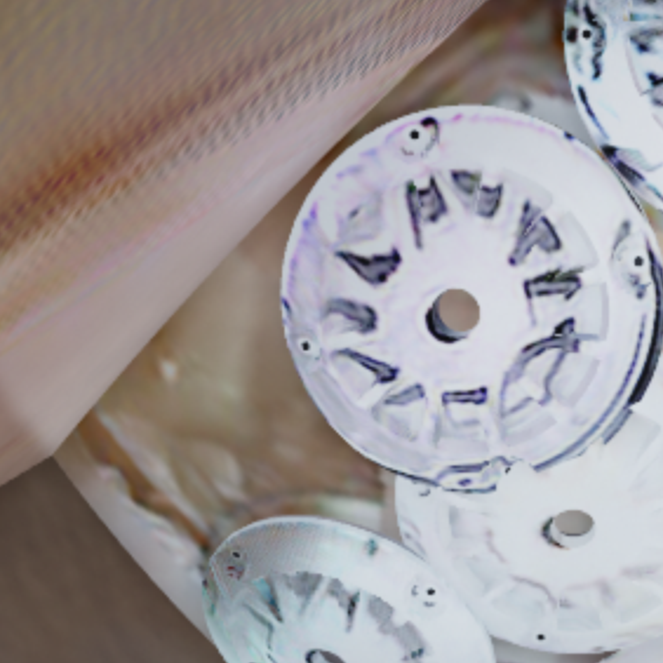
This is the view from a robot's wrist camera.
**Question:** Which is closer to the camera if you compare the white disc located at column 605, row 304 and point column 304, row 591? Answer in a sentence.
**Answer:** Between the white disc located at column 605, row 304 and point column 304, row 591, the one closer to the camera is the white disc located at column 605, row 304.

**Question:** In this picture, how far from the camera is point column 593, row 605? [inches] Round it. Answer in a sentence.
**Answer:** Measured from the camera, point column 593, row 605 is 9 in away.

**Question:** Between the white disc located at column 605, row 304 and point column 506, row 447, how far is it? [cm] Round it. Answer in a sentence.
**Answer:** The 3D distance between point column 506, row 447 and the white disc located at column 605, row 304 comes to 6 cm.

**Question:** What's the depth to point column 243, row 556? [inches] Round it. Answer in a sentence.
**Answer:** Relative to the camera, point column 243, row 556 sits at a depth of 12 in.

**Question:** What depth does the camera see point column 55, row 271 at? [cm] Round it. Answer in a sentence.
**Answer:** Point column 55, row 271 lies at roughly 15 cm from the camera.

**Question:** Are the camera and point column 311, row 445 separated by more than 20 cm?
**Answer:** Yes.

